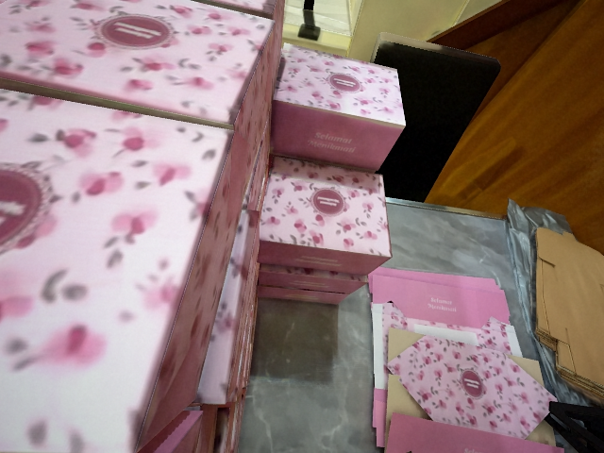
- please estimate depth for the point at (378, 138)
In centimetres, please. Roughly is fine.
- 27 centimeters
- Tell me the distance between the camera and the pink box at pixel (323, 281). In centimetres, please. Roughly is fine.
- 33 centimeters
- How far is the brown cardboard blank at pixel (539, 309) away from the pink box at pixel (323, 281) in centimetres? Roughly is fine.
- 47 centimeters
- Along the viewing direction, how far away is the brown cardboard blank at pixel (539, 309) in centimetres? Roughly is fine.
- 47 centimeters
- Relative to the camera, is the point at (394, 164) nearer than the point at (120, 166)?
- nope
